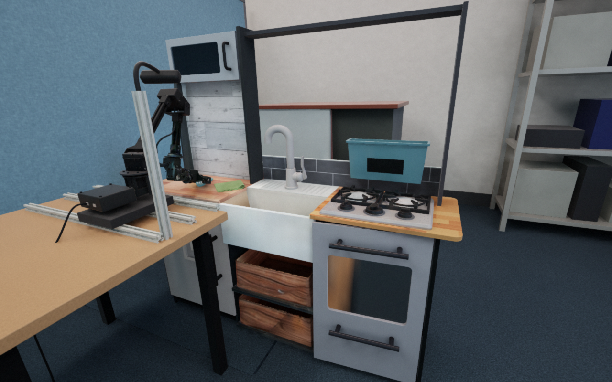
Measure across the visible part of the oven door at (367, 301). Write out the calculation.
Physical span: about 32.7 cm
Edge pixels: (313, 295), (425, 309)
Apparent span = sqrt((425 - 313)^2 + (309 - 295)^2) = 113 px
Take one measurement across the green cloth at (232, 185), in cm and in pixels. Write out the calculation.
Physical span: about 10.6 cm
Edge pixels: (215, 188), (243, 184)
Apparent span = sqrt((243 - 215)^2 + (188 - 184)^2) = 28 px
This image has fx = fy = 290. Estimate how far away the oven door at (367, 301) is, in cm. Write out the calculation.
Depth = focal length * physical span / apparent span = 290 * 32.7 / 113 = 83.9 cm
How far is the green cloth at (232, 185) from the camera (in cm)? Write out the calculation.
Depth = focal length * physical span / apparent span = 290 * 10.6 / 28 = 109.8 cm
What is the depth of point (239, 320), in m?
1.183
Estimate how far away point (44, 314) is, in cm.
47.3
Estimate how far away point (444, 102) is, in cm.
223.2
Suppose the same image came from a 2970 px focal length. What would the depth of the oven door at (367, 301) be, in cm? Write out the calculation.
Depth = focal length * physical span / apparent span = 2970 * 32.7 / 113 = 859.5 cm
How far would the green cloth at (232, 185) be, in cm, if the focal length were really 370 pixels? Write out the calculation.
Depth = focal length * physical span / apparent span = 370 * 10.6 / 28 = 140.1 cm
